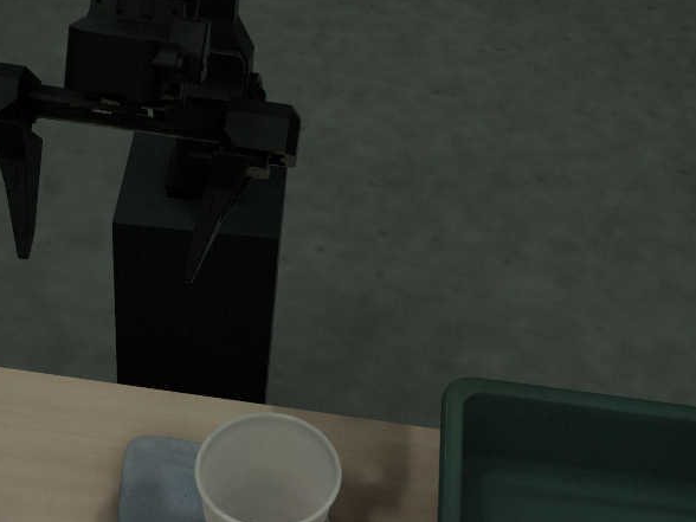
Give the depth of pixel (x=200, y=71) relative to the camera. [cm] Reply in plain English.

Pixel (x=200, y=71) has a depth from the camera of 65.4 cm.

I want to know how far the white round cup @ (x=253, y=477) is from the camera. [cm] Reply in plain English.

The camera is separated from the white round cup @ (x=253, y=477) by 86.7 cm.

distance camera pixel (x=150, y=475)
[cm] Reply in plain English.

In this image, the depth of pixel (x=150, y=475) is roughly 90.3 cm.

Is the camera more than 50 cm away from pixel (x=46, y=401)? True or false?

True

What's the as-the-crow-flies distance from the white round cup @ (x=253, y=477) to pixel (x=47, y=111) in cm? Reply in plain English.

Straight-line distance, the white round cup @ (x=253, y=477) to pixel (x=47, y=111): 28.7 cm.

